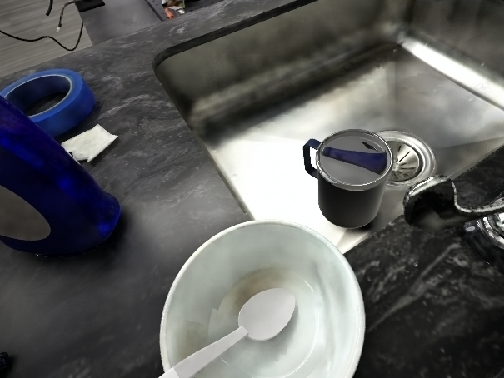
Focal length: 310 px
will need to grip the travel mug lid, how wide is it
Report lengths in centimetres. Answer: 9.1 centimeters
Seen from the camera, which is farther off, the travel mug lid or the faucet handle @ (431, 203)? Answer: The travel mug lid
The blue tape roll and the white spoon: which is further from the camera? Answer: The blue tape roll
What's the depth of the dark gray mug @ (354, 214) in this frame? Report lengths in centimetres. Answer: 38.8 centimeters
